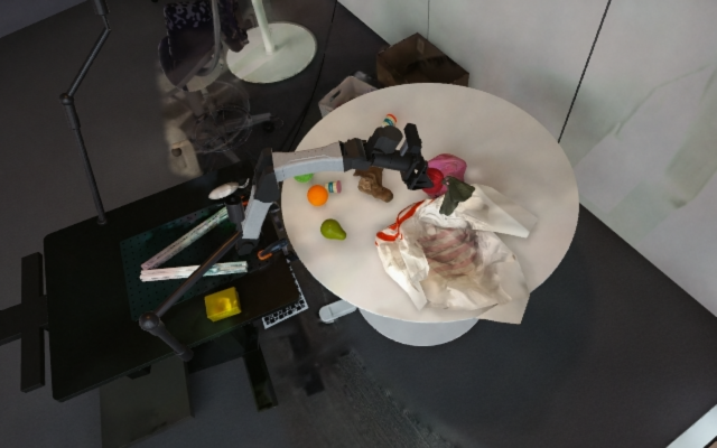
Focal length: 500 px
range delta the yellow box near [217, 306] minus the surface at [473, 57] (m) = -1.18
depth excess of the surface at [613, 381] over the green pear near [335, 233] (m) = 0.47
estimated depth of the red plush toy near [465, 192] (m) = 1.40
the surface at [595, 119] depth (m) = 2.17
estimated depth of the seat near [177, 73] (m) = 2.34
